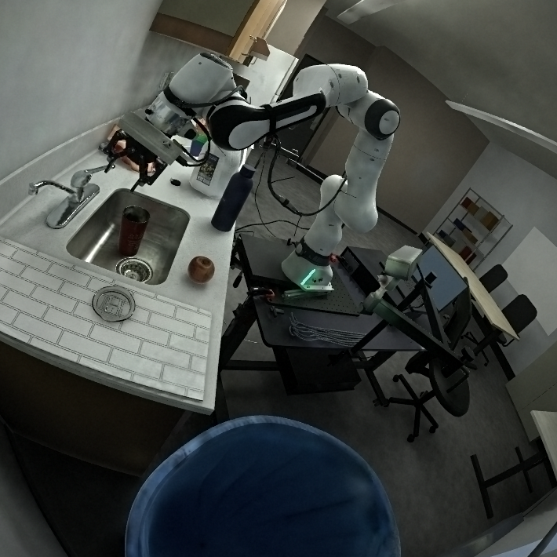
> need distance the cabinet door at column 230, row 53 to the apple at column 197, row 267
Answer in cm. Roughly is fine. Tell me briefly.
Straight line: 86 centimeters.
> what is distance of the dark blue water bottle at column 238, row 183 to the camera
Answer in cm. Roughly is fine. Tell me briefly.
I'd say 83 centimeters.
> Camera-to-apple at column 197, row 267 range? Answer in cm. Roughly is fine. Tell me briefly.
67 centimeters from the camera.
